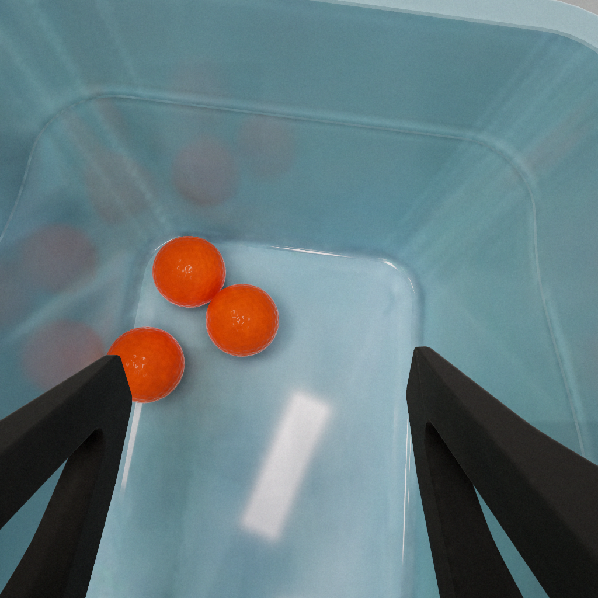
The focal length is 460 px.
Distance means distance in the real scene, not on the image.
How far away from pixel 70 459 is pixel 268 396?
203mm

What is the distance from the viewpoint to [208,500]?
0.269 meters

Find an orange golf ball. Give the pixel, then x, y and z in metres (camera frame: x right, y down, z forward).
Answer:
(239, 312), at (-0.033, 0.007, 0.253)

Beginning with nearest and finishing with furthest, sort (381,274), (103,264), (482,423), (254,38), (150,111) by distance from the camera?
(482,423) < (254,38) < (150,111) < (103,264) < (381,274)

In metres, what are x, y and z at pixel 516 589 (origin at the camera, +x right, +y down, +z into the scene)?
(0.034, 0.046, 0.072)

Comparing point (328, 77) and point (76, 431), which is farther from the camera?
point (328, 77)

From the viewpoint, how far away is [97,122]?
0.652ft

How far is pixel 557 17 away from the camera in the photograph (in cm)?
14.3

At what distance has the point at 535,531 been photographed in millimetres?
49

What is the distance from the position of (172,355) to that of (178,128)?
11.9cm

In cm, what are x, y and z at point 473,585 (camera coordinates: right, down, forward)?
(2.8, 4.5, 7.2)

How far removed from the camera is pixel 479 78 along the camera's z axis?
0.162m

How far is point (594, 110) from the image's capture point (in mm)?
152

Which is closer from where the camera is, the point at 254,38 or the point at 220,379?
the point at 254,38

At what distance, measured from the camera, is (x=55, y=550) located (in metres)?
0.078

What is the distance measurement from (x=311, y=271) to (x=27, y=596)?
247 mm

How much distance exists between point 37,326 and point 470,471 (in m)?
0.188

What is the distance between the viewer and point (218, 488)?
0.271 metres
